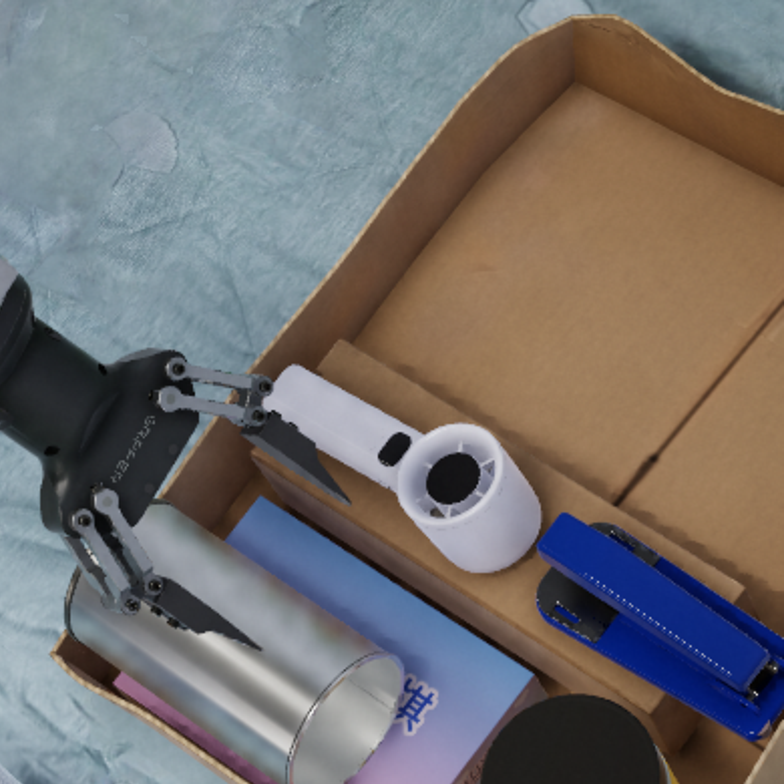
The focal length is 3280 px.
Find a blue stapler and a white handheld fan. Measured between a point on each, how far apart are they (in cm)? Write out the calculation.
Blue stapler: at (636, 583), depth ≈ 152.2 cm
White handheld fan: at (455, 465), depth ≈ 157.4 cm
Offset across the image ≈ 9.8 cm
Depth offset = 157.4 - 152.2 = 5.2 cm
Distance = √(offset across the image² + depth offset²) = √(9.8² + 5.2²) = 11.1 cm
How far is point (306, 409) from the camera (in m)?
1.640
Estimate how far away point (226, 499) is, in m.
1.724
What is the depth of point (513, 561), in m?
1.593
